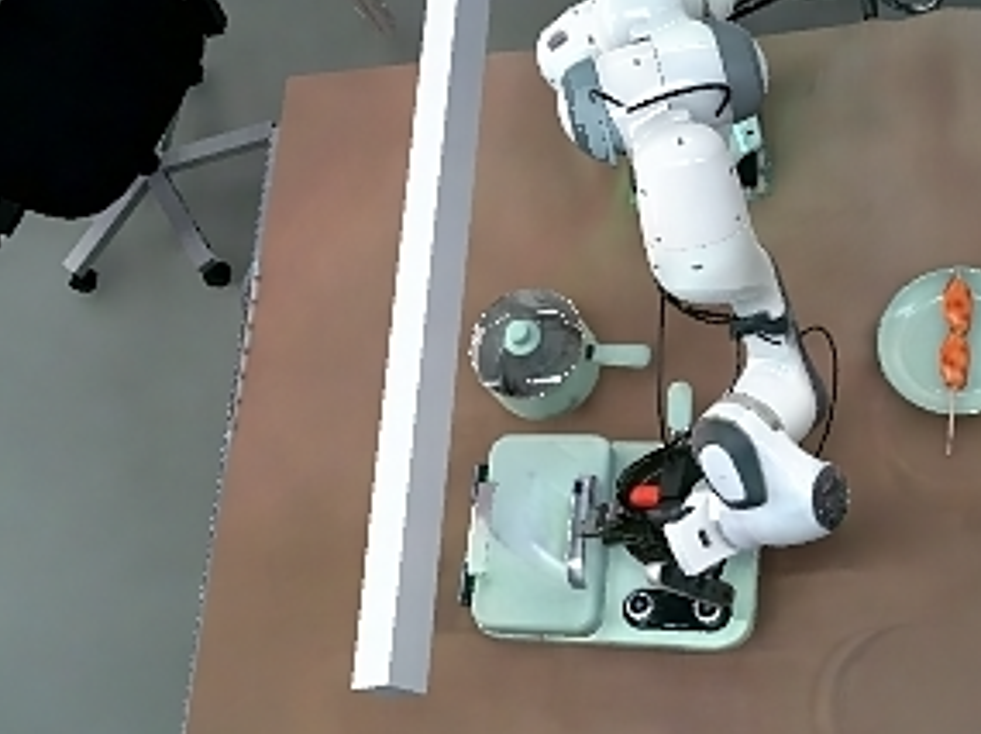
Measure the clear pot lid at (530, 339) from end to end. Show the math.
Real size ≈ 15.3 cm
Edges: (485, 385), (567, 303)
Size in pixels = √((567 - 485)² + (385 - 303)²) = 116 px
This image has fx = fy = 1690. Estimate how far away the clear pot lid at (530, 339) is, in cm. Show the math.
Distance from the camera = focal length · real size / size in pixels = 1690 · 15.3 / 116 = 222.9 cm
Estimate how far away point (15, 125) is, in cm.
319.5
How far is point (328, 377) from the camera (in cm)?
244.0
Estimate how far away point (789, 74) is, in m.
2.397
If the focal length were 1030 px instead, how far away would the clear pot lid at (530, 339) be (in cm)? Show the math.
Distance from the camera = focal length · real size / size in pixels = 1030 · 15.3 / 116 = 135.9 cm
